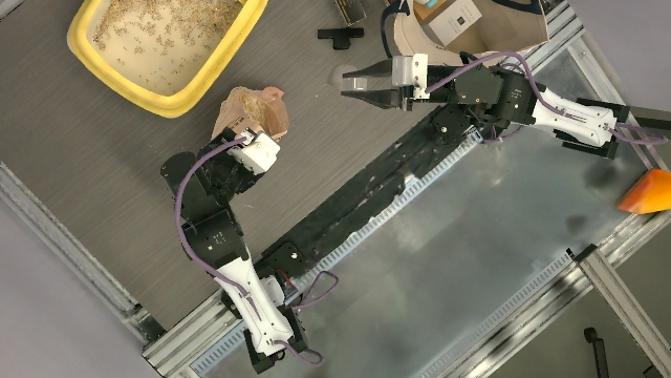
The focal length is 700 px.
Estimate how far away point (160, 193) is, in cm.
149.5
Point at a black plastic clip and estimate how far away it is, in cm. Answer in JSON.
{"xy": [336, 36], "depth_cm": 149.2}
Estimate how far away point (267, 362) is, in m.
1.095
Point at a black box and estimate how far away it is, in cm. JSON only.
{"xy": [348, 13], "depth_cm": 145.4}
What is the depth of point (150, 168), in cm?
148.3
